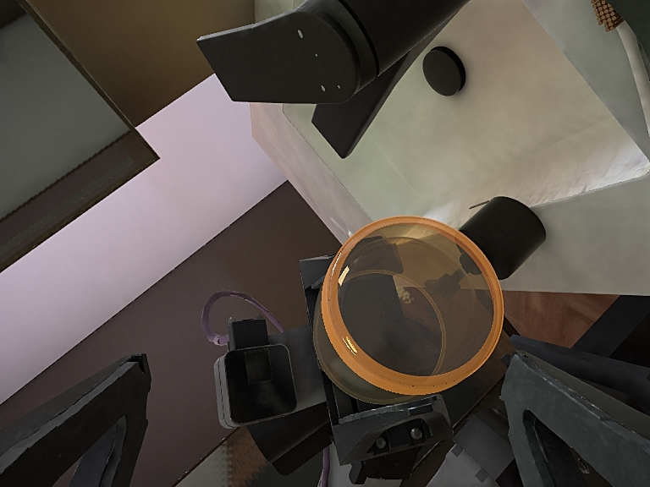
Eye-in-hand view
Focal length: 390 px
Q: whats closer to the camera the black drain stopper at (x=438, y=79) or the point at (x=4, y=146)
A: point at (x=4, y=146)
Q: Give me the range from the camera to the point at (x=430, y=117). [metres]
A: 0.637
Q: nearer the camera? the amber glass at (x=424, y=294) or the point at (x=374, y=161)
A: amber glass at (x=424, y=294)
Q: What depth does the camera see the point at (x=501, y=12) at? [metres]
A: 0.417
